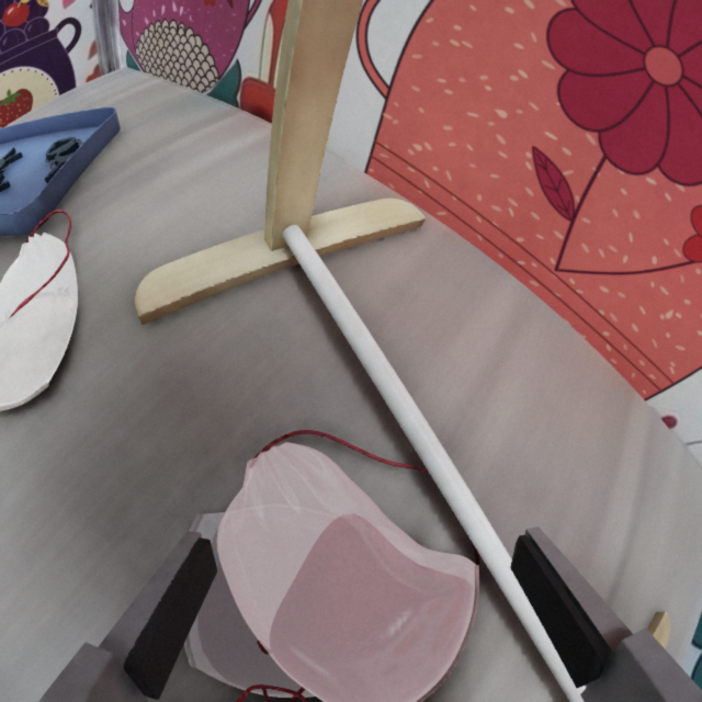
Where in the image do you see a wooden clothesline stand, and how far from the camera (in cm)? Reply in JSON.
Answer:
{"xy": [320, 31], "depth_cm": 9.9}

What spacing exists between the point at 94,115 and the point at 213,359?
36.1 centimetres

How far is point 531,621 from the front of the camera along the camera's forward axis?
12.3 cm

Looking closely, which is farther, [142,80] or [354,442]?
[142,80]

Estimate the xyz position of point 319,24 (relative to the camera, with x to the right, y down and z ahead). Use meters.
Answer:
(-0.012, -0.126, 0.095)

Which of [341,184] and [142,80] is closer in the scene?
[341,184]

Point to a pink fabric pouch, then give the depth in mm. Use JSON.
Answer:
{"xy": [330, 630], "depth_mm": 116}

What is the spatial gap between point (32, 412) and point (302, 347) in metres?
0.178

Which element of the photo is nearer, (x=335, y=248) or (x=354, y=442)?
(x=354, y=442)

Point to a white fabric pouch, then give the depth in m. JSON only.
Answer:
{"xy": [25, 293], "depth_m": 0.170}

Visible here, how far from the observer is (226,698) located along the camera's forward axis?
107 millimetres

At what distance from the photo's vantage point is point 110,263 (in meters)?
0.208

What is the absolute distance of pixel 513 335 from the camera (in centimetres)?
24.4

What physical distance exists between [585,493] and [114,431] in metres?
0.299

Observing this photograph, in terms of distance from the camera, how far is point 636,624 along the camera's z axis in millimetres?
148

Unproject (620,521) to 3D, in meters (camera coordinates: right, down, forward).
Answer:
(0.200, 0.127, 0.188)

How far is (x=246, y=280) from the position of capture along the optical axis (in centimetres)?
21.6

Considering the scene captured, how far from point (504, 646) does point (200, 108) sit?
563 mm

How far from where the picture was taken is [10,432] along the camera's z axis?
141mm

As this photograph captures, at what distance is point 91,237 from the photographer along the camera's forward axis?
8.46 inches
